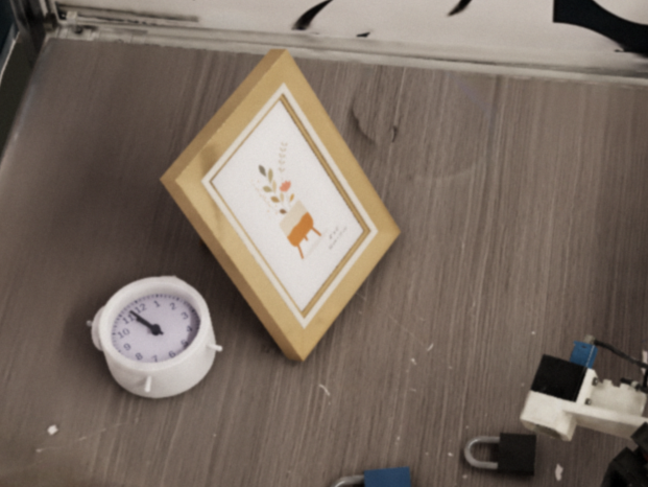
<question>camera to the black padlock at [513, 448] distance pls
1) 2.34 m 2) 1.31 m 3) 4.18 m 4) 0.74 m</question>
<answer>2</answer>
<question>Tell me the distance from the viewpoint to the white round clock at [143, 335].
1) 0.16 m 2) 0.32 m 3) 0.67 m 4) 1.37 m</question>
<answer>4</answer>
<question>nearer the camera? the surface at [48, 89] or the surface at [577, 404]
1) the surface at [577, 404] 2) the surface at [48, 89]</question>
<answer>1</answer>
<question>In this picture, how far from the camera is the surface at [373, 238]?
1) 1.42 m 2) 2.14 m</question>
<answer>1</answer>
